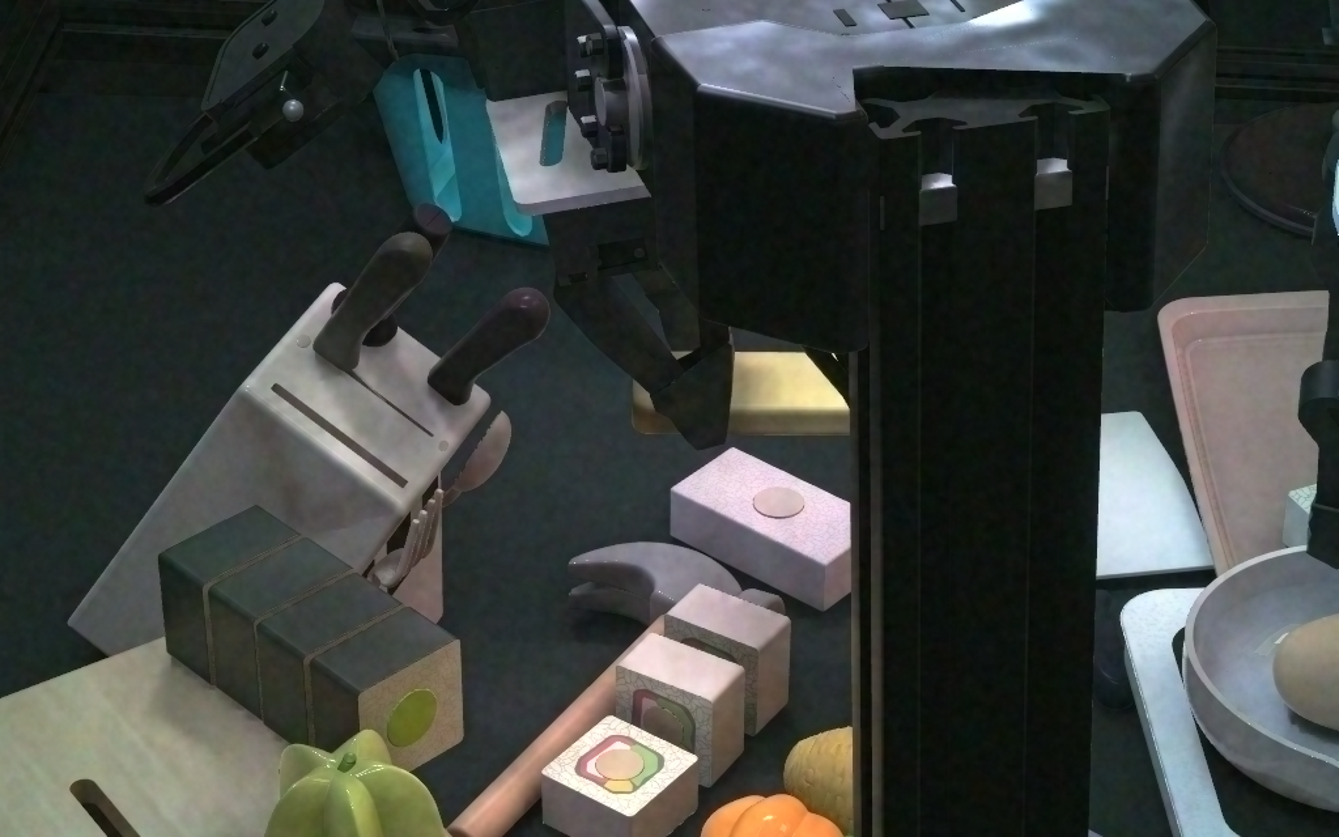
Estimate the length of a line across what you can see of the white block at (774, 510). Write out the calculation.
Real span ≈ 4.1 cm
Edges: (744, 572), (792, 476)
Apparent span = √((792 - 744)² + (572 - 476)²) = 107 px
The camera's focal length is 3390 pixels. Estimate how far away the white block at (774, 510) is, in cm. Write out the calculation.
Distance from the camera = focal length × real span / apparent span = 3390 × 4.1 / 107 = 129.9 cm
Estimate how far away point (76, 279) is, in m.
1.382
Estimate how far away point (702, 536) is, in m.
1.221
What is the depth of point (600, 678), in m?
1.138
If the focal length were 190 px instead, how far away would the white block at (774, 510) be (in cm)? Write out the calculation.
Distance from the camera = focal length × real span / apparent span = 190 × 4.1 / 107 = 7.3 cm
